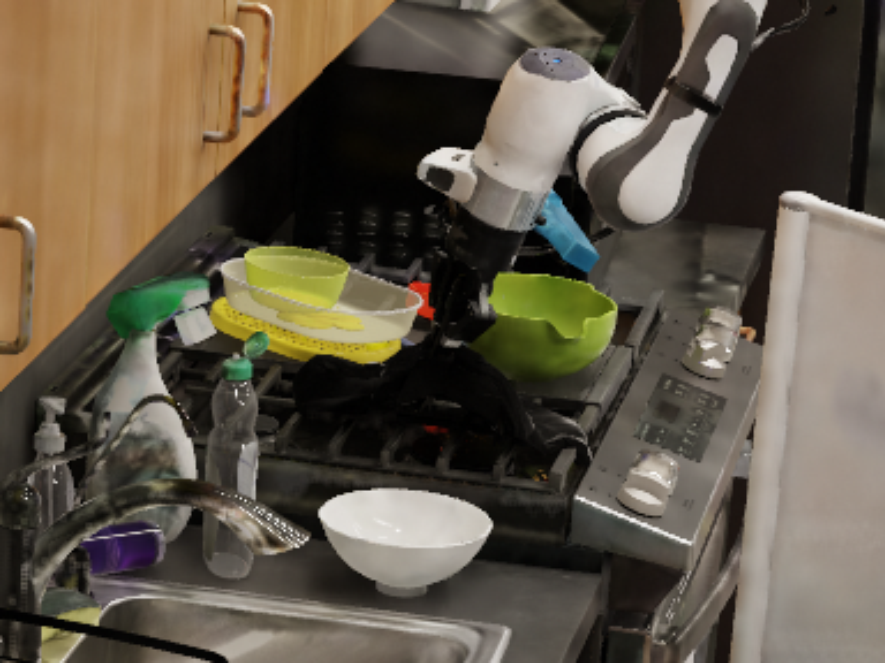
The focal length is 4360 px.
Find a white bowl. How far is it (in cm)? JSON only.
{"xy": [422, 553], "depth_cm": 431.1}
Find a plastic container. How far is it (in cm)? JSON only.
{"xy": [356, 316], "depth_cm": 475.6}
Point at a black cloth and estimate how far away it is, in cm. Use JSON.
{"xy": [314, 380], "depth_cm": 448.5}
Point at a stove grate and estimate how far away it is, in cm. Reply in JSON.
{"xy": [339, 438], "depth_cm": 453.0}
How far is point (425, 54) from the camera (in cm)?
533.7
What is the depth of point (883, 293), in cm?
388.8
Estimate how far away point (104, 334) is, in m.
4.783
